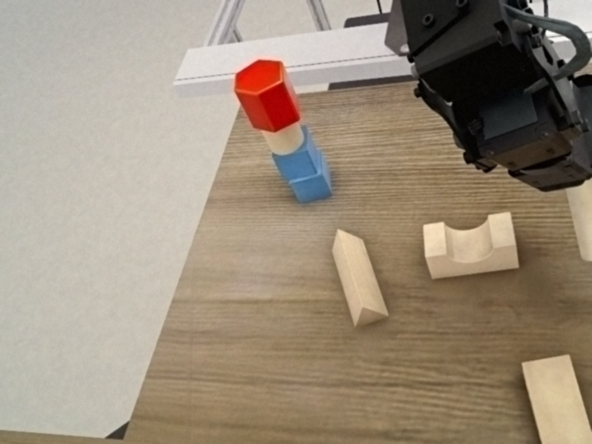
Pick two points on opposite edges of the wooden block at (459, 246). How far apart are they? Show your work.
Actual size ≈ 6.1 cm
Edges: (424, 252), (515, 239)
Apparent size = sqrt((515 - 424)^2 + (252 - 239)^2) = 92 px
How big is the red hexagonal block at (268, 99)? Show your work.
Actual size ≈ 5.2 cm
Edges: (251, 64), (283, 127)
Apparent size = sqrt((283 - 251)^2 + (127 - 64)^2) = 71 px
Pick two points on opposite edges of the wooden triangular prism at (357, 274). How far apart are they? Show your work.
Actual size ≈ 2.6 cm
Edges: (340, 280), (373, 269)
Apparent size = sqrt((373 - 340)^2 + (280 - 269)^2) = 35 px
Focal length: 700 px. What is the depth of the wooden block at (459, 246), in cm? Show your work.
Distance from the camera = focal length * actual size / apparent size = 700 * 6.1 / 92 = 46.4 cm
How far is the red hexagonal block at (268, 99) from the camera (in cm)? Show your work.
Distance from the camera = focal length * actual size / apparent size = 700 * 5.2 / 71 = 51.3 cm
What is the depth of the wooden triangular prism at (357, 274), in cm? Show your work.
Distance from the camera = focal length * actual size / apparent size = 700 * 2.6 / 35 = 52.0 cm
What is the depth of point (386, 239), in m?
0.544
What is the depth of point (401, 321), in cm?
49.6
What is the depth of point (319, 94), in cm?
67.6
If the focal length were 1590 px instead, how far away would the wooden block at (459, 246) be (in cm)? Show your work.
Distance from the camera = focal length * actual size / apparent size = 1590 * 6.1 / 92 = 105.4 cm
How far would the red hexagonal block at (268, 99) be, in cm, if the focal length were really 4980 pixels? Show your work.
Distance from the camera = focal length * actual size / apparent size = 4980 * 5.2 / 71 = 364.7 cm
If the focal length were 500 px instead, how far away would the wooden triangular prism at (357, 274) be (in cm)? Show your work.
Distance from the camera = focal length * actual size / apparent size = 500 * 2.6 / 35 = 37.1 cm
